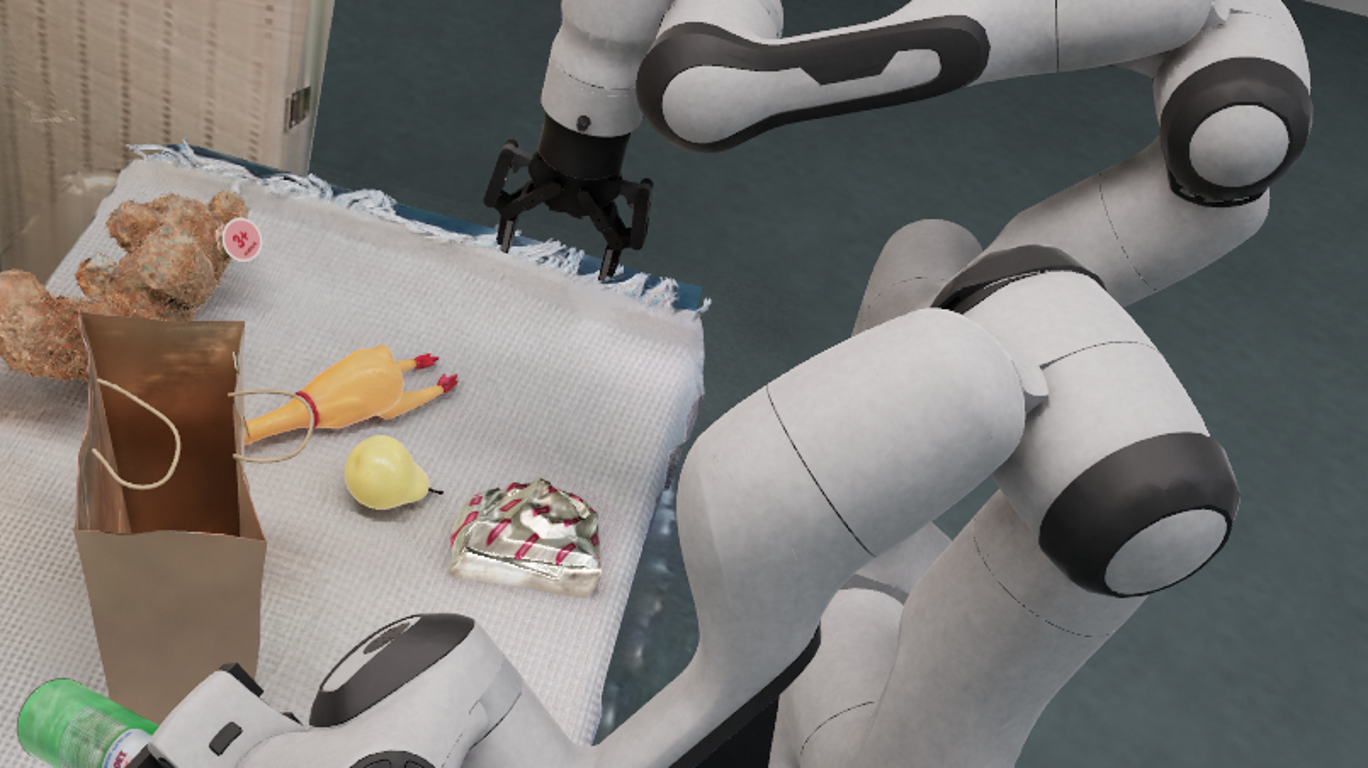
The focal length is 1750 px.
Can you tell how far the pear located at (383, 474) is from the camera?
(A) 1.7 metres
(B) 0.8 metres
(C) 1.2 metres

A

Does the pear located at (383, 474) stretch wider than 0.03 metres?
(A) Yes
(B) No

A

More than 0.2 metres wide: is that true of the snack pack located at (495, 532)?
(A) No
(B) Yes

A

